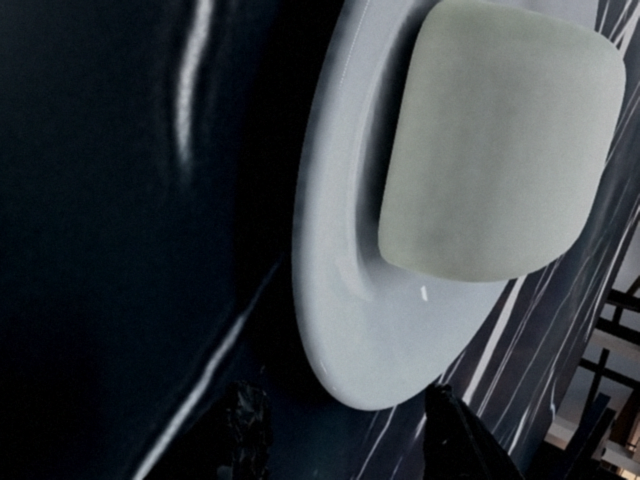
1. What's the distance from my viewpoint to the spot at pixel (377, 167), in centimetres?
16.4 centimetres.
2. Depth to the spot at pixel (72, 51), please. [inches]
3.7 inches.
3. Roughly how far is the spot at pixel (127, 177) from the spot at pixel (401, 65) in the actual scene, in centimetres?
7.4 centimetres.
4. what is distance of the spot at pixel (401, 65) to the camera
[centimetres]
15.7 centimetres.
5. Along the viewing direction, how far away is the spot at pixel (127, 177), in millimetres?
108 millimetres.
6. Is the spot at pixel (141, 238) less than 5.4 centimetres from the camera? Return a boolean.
False
